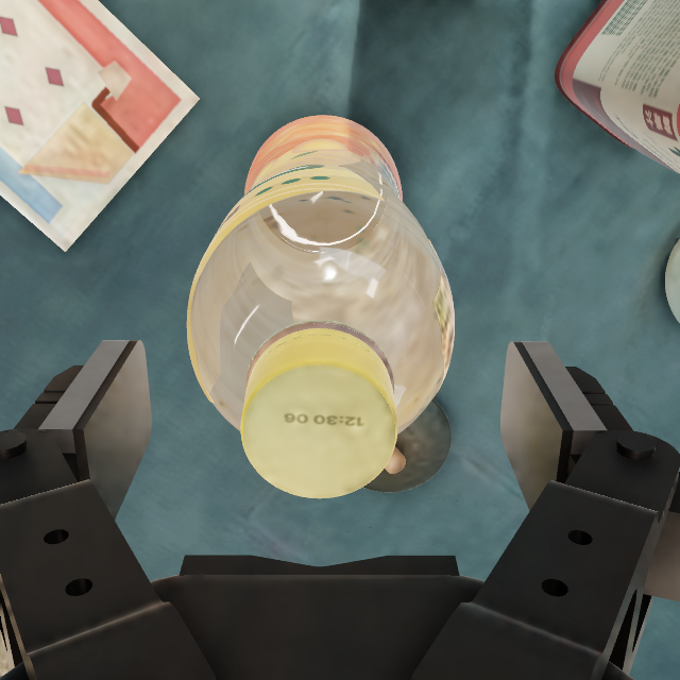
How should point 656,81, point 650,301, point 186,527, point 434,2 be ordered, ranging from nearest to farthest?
point 656,81 < point 434,2 < point 650,301 < point 186,527

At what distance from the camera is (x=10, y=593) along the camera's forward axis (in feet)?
0.240

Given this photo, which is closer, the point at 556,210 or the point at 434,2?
the point at 434,2

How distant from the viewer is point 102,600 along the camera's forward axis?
2.85 inches

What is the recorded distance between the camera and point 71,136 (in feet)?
1.100

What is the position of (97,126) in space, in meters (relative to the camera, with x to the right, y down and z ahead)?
(-0.104, -0.091, 0.334)

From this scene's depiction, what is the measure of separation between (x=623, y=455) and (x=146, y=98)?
11.03 inches

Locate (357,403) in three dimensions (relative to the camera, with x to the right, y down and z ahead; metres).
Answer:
(0.003, 0.012, 0.145)

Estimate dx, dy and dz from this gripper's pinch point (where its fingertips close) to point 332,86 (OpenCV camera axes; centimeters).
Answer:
(-0.1, -11.6, 17.8)

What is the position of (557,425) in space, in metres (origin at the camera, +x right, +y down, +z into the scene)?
(0.033, 0.013, 0.117)

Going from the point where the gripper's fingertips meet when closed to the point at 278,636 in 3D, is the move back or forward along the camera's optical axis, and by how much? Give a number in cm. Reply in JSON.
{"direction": "back", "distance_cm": 7.7}

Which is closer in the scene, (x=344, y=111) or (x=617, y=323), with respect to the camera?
(x=344, y=111)

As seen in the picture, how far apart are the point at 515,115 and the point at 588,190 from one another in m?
0.048

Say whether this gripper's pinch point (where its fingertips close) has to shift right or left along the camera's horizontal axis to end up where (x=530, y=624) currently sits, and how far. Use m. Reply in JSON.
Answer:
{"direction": "right", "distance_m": 0.020}

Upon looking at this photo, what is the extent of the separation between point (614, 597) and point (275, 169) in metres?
0.206

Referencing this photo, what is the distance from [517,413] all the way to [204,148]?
23.9 centimetres

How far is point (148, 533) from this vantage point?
1.377 ft

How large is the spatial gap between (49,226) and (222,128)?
0.296ft

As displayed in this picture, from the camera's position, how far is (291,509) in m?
0.414

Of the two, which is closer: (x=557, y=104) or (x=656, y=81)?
(x=656, y=81)

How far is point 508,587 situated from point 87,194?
31.1 cm

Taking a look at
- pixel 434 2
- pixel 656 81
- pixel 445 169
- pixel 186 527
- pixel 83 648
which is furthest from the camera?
pixel 186 527

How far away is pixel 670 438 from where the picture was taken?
1.312 ft

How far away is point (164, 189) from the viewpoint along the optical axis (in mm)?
347

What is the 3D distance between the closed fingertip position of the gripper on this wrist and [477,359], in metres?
0.239

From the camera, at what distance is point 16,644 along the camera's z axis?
0.290ft

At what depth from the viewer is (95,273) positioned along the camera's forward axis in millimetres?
362
